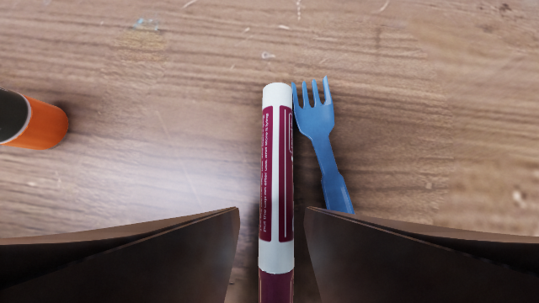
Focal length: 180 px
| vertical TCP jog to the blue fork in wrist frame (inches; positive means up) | 1 |
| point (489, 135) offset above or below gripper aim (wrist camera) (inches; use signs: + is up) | 1 |
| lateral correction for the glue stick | left |
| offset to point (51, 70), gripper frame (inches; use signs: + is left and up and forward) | 5, 2, 2 |
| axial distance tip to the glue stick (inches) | 1 |
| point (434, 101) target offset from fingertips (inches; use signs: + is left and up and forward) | -4, 2, 2 |
